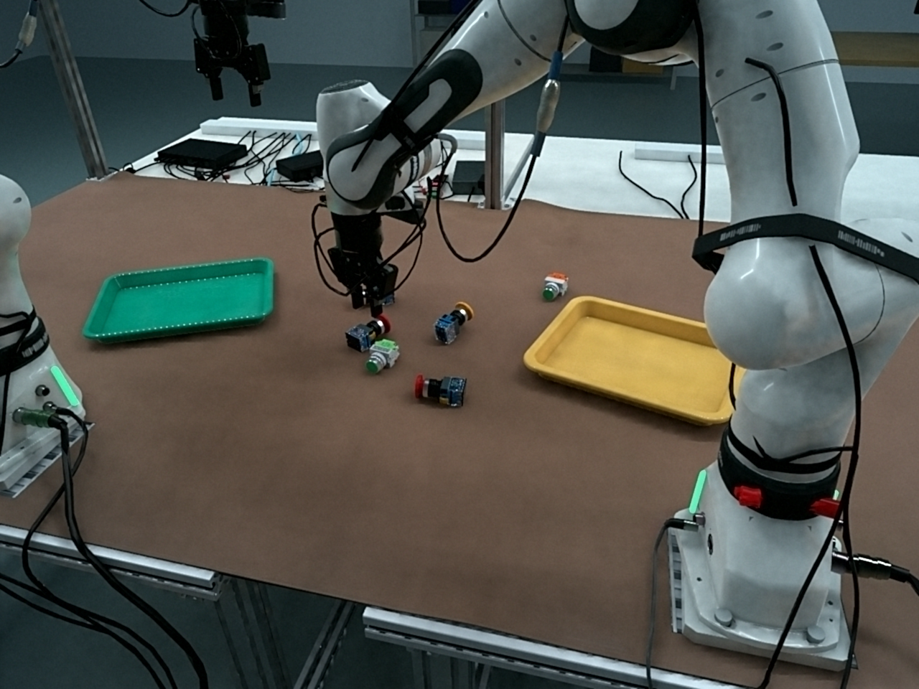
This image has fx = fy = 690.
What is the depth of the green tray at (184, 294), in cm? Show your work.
Physical size ≈ 33.3 cm
Opposite edges: (91, 311), (272, 288)
Size in the image = √((272 - 91)² + (311 - 288)²) = 182 px
Depth = focal length × physical size / size in the image = 690 × 33.3 / 182 = 126.2 cm
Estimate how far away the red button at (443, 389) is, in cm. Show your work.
Physical size ≈ 7.9 cm
Opposite edges: (414, 387), (465, 392)
Size in the image = √((465 - 414)² + (392 - 387)²) = 51 px
Depth = focal length × physical size / size in the image = 690 × 7.9 / 51 = 106.9 cm
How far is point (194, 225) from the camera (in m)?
1.697
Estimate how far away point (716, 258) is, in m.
0.711
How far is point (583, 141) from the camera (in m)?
2.218
